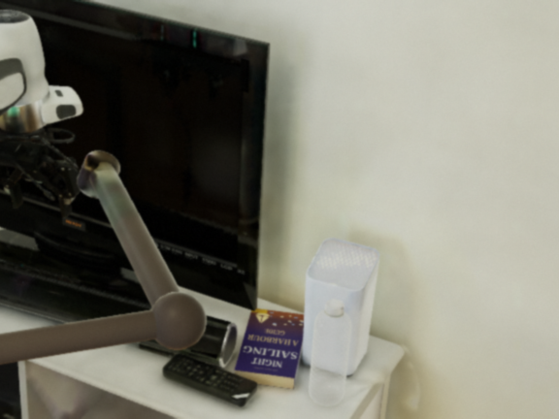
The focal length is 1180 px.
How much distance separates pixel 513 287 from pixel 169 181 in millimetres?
625

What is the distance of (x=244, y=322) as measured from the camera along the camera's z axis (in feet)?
7.136

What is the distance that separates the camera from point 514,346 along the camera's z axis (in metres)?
2.045

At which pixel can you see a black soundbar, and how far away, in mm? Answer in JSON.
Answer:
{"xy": [25, 286], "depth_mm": 2126}

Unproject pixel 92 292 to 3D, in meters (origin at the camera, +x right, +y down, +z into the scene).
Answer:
(-0.332, 0.147, 2.096)

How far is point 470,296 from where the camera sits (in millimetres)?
2044

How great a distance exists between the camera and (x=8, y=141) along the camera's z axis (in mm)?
1717

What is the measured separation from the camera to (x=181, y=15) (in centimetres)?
207.8

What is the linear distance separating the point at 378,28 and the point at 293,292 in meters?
0.567

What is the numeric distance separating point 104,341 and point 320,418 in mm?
985

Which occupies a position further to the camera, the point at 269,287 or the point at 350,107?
the point at 269,287

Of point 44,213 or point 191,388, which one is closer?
point 191,388

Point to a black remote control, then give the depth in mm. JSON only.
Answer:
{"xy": [243, 393], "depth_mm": 1962}

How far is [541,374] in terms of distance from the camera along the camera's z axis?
2.044 m

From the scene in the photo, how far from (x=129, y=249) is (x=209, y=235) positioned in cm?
97.7

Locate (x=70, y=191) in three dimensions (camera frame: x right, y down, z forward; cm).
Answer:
(-32.8, -2.8, 184.8)

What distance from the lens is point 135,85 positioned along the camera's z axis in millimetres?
2034

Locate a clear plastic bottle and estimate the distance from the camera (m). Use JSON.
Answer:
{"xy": [327, 361], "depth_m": 1.927}

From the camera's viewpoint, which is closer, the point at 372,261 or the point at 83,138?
the point at 372,261

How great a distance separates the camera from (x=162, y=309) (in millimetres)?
1034
